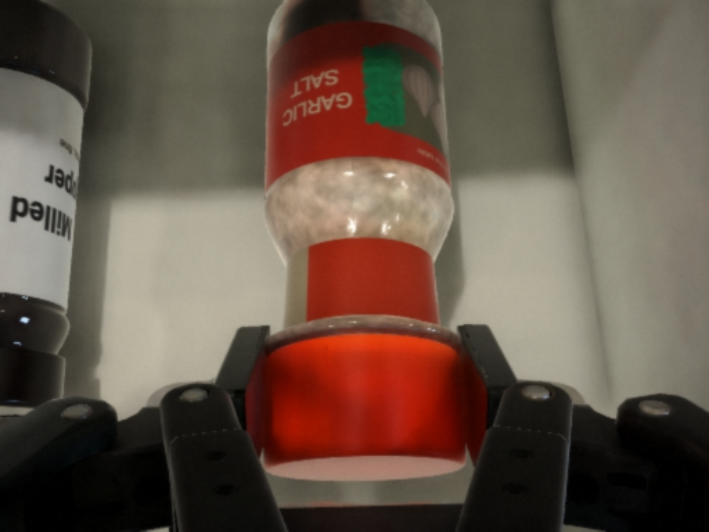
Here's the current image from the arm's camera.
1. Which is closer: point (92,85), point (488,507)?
Point (488,507) is closest.
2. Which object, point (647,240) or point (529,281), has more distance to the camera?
Probably point (529,281).
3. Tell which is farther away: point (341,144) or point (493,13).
The more distant is point (493,13).
